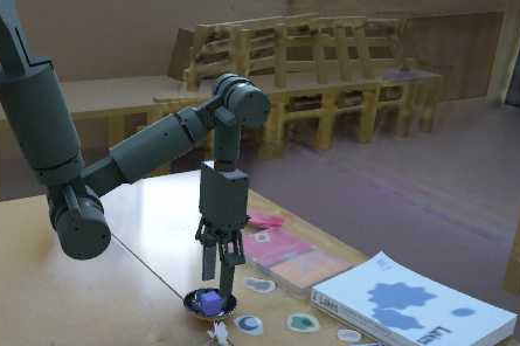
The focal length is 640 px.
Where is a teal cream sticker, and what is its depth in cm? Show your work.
Location: (307, 320)
Edge pixels: (287, 322), (318, 322)
Size in the image = 318 - 287 = 31 px
Actual size ≈ 5.7 cm
Depth = focal length · actual size / size in the image = 640 · 5.7 / 31 = 117.7 cm
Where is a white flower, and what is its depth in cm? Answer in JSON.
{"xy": [221, 327], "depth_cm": 107.8}
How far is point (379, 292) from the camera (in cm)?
120.3
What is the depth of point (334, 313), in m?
1.181
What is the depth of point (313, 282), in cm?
126.0
